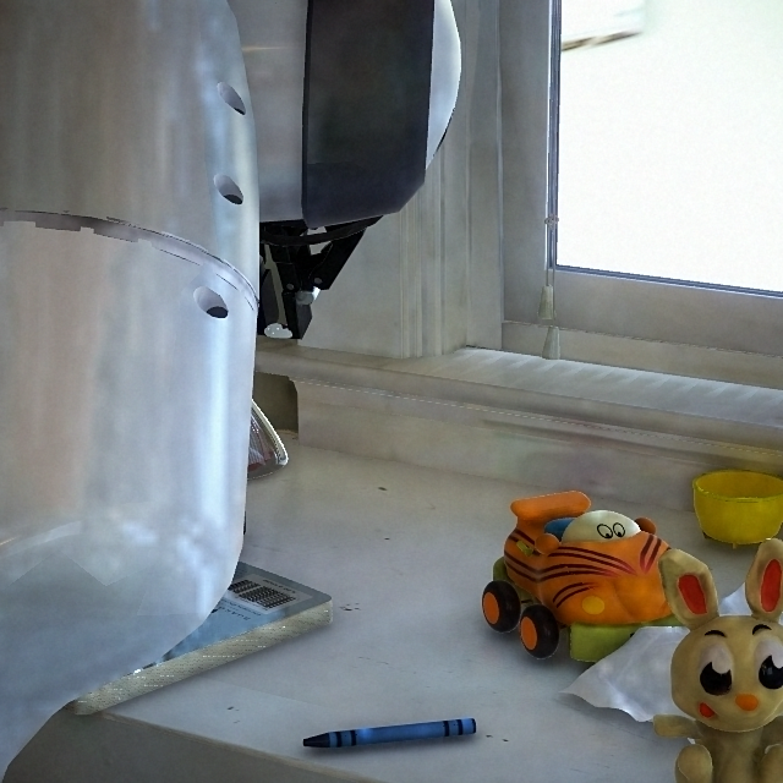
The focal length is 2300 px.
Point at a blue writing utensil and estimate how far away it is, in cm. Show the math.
Pixel: (365, 737)
Opposite edges: (303, 742), (475, 725)
Span in pixels = sqrt((475 - 303)**2 + (742 - 725)**2) = 173 px
True span ~ 8.5 cm
Distance = focal length * true span / span in pixels = 2300 * 8.5 / 173 = 113.0 cm
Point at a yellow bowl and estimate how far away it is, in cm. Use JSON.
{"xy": [732, 520], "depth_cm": 137.9}
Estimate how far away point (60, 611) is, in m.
0.56
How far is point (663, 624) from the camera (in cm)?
121.1
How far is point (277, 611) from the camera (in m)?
1.26
